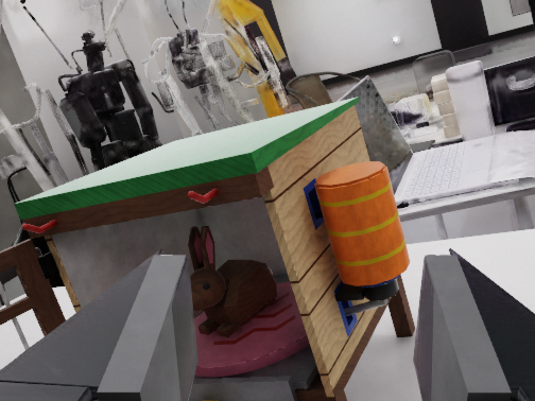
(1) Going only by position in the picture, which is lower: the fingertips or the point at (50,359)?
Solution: In the picture, the point at (50,359) appears lower than the fingertips.
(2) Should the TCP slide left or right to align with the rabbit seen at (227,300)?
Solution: I'm going with left.
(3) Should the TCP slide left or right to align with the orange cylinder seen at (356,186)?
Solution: I'm going with right.
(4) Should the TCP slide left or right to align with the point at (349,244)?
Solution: I'm going with right.
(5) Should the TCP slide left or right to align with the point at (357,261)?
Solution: I'm going with right.
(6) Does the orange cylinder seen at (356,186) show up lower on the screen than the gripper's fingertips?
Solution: No.
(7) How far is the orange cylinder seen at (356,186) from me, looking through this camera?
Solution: Maybe 0.377 m.
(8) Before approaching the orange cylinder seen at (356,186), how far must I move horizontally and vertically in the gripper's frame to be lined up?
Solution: The in-plane displacement from the gripper axis to the orange cylinder seen at (356,186) amounts to 0.029 m right and 0.085 m down.
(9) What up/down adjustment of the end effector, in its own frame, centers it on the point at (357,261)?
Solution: In the end effector's frame, the vertical correction needed to align with the point at (357,261) is 0.134 m down.
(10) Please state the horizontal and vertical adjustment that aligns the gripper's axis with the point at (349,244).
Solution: In the gripper frame, pointing the fingers straight at the point at (349,244) calls for a shift of 0.026 m right and 0.123 m down.
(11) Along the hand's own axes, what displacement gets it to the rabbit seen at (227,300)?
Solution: Shift 0.061 m left, 0.206 m down and 0.288 m forward.
